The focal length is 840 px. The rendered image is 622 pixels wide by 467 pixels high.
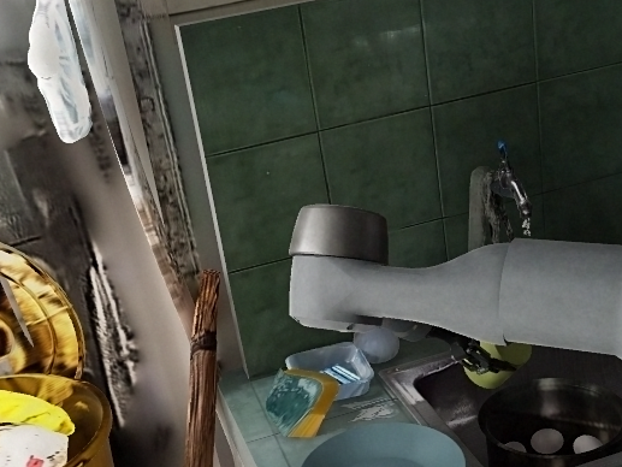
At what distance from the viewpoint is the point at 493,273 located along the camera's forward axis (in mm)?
681

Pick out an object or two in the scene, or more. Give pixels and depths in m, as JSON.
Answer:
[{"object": "yellow green sponge", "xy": [294, 406], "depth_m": 1.333}]

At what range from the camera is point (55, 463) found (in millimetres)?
1387

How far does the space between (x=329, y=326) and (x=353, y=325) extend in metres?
0.021

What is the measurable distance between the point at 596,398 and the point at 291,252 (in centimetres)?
78.6

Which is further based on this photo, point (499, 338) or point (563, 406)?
point (563, 406)

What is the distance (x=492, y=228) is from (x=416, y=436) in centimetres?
43.9

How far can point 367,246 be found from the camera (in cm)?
74.9

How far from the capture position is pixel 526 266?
0.669 m

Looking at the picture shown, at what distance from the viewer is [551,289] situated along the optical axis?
65.4 centimetres

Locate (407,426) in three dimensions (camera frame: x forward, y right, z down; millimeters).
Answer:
(1235, 144, 289)

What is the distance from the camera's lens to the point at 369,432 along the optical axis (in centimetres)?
124.3

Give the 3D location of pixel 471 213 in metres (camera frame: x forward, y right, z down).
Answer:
(1.500, 0.285, -0.034)

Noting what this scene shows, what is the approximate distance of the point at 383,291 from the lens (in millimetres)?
715

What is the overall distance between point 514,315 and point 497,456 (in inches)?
26.23

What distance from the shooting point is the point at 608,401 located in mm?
1316
